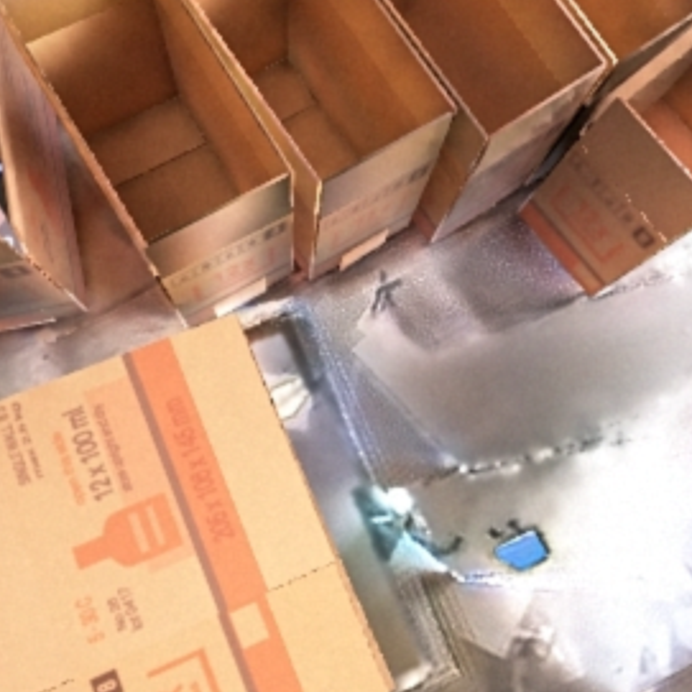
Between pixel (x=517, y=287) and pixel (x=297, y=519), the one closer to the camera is pixel (x=297, y=519).
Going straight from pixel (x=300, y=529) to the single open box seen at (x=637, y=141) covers 375 mm.
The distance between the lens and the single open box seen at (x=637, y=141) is 500 mm.
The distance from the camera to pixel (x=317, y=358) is 640 mm.
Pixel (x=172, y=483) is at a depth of 511 mm.
